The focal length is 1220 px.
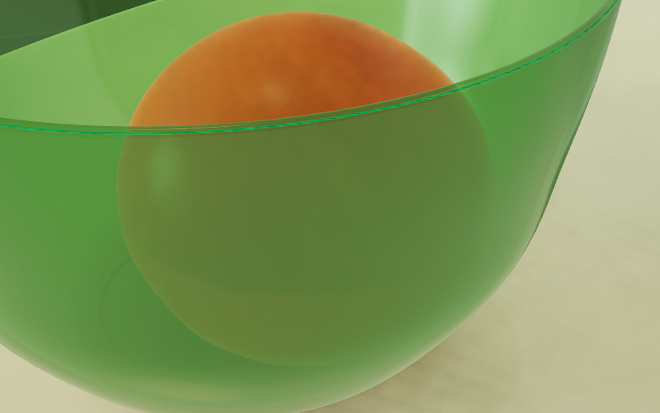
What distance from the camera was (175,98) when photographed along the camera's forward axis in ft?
0.735

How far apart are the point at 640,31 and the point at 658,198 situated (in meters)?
0.107

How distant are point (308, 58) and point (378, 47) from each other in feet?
0.051

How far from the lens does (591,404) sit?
0.245 meters

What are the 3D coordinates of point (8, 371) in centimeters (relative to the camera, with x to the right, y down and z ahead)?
(-6.8, 3.5, 25.9)

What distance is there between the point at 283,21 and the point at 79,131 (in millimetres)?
74

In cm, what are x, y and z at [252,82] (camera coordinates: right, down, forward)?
(-1.4, -2.2, 21.8)

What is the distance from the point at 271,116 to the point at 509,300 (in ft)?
0.287

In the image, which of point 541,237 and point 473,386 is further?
point 541,237

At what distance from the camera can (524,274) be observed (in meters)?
0.284

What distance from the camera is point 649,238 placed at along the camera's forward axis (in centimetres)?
29.5

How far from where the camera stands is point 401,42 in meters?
0.239

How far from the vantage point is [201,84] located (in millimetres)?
222

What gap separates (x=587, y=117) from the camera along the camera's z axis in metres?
0.349

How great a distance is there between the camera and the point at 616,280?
281 millimetres

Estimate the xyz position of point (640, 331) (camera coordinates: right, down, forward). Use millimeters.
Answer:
(67, 27, 264)

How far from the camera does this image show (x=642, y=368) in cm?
25.4
